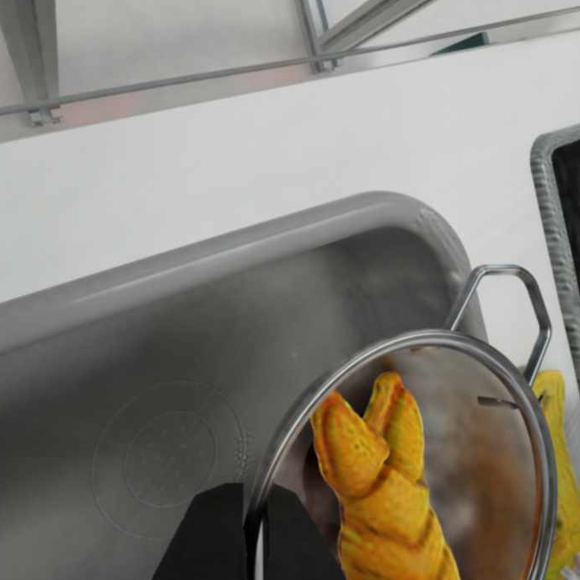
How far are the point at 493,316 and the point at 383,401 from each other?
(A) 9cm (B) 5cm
(A)

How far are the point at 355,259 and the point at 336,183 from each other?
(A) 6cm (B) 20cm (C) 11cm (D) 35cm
(A)

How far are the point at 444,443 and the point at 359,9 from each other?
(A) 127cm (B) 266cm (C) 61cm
(C)

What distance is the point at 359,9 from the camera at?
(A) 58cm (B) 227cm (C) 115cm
(A)

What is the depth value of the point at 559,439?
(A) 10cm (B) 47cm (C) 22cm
(C)

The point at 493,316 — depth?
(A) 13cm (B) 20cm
(B)

